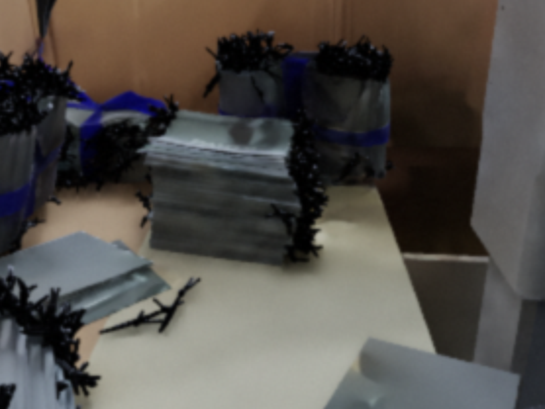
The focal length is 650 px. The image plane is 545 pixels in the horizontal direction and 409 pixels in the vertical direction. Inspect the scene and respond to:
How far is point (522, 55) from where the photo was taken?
63.5 cm

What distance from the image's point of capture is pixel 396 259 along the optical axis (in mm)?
828

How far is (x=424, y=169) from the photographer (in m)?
1.316

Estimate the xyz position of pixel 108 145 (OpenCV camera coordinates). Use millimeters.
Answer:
(-256, -92, 978)

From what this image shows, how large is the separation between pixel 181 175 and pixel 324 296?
8.55 inches

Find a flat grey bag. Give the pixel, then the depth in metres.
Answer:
(128, 294), 0.714 metres

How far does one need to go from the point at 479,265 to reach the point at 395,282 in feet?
2.003

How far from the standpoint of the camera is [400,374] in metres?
0.616

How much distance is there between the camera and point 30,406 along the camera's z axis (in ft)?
1.370

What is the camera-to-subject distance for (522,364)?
2.304 feet

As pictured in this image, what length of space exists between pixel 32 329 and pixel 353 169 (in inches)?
26.67

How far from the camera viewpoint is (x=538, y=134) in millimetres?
599

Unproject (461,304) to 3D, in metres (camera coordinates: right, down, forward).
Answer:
(0.362, 0.192, 1.363)

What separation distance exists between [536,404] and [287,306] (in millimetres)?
262

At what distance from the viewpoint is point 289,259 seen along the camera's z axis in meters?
0.814
